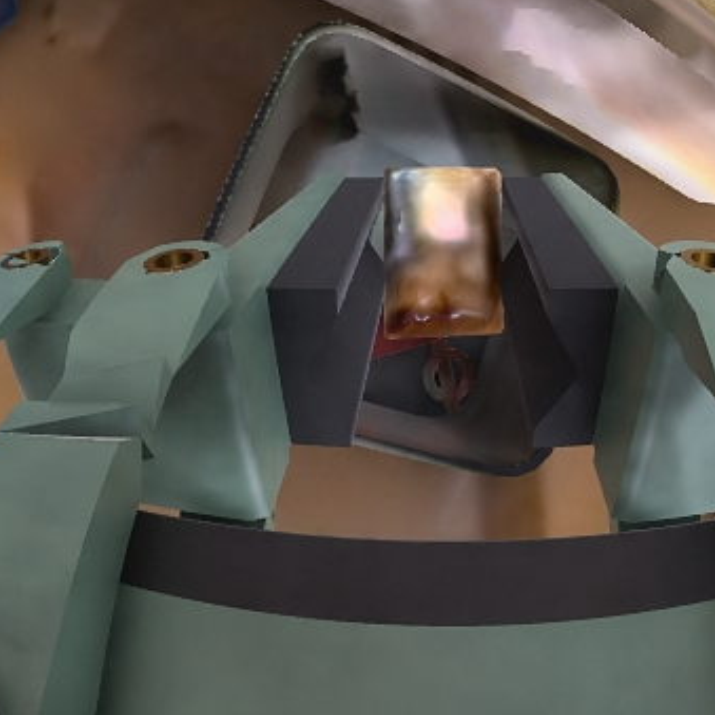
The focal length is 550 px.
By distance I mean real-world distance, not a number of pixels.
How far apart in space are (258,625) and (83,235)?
0.447 ft

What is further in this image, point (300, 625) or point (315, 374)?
point (315, 374)

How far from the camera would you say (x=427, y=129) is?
0.426 feet

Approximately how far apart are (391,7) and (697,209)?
5.40 inches

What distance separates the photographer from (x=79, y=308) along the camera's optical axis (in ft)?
0.170

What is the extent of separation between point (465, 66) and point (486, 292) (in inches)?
3.67

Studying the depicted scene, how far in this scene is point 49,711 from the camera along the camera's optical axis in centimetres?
1.5

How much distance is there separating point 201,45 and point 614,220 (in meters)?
0.126

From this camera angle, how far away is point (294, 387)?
0.208 ft

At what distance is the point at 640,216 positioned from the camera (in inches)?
6.65

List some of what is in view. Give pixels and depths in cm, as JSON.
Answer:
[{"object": "small wrapped candy", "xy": [433, 277], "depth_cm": 9.8}]

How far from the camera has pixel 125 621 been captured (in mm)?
23

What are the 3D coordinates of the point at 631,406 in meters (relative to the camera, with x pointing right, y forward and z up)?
(0.026, 0.048, -0.006)

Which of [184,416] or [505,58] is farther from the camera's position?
[505,58]

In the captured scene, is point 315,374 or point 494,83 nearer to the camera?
point 315,374

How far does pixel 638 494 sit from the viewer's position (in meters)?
0.051

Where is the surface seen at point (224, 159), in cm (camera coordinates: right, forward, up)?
(-3.7, 13.9, 5.2)

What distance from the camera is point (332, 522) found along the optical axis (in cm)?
15.2
